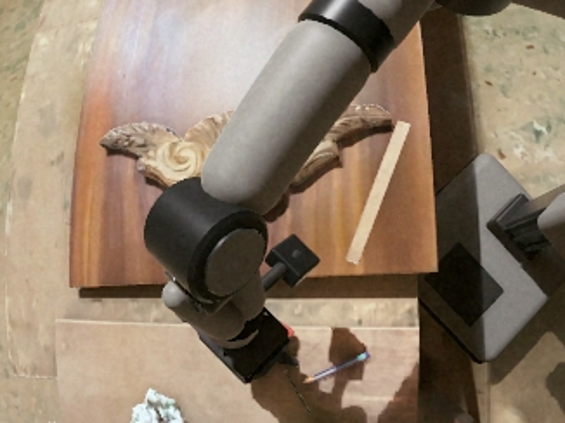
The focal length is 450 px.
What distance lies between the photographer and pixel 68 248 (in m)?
0.66

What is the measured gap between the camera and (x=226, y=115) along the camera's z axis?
60.8 cm

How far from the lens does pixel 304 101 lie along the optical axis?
255 millimetres

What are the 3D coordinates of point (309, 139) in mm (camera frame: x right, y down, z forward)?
(15, -43, 266)

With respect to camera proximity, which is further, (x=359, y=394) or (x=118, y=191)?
(x=118, y=191)

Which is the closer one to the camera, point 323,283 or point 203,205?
point 203,205

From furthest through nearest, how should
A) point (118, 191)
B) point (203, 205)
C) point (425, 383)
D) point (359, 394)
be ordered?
point (425, 383) > point (118, 191) > point (359, 394) > point (203, 205)

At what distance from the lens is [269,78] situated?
260mm

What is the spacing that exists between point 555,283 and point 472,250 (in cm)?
28.8

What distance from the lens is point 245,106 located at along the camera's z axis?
264 millimetres

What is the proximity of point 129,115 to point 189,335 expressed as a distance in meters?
0.34

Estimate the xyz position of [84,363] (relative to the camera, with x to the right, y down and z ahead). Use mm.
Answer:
(-312, 214, 612)

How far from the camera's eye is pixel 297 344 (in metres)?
0.58

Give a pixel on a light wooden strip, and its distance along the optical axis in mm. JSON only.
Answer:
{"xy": [363, 224], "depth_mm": 567}

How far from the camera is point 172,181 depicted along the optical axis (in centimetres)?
60.1

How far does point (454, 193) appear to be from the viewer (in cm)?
121.5

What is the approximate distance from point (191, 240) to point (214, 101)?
432 millimetres

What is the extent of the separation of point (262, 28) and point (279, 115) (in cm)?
45.8
